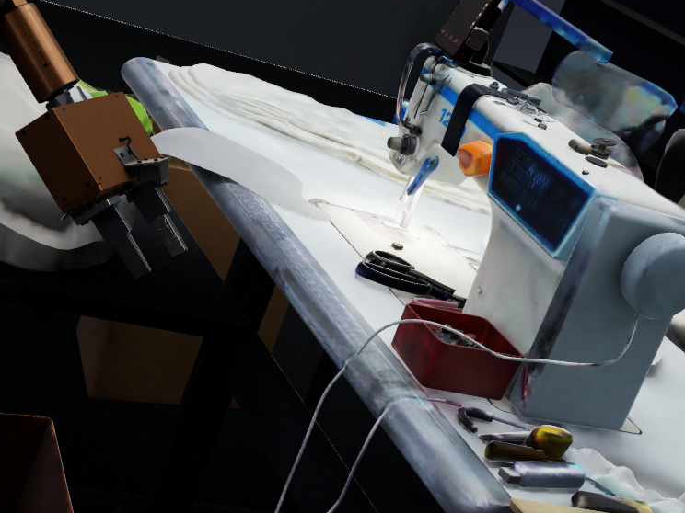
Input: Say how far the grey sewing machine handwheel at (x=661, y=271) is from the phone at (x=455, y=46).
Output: ~47 centimetres.
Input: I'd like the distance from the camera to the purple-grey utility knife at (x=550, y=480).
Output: ~124 centimetres.
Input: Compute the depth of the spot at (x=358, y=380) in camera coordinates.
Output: ~137 centimetres.
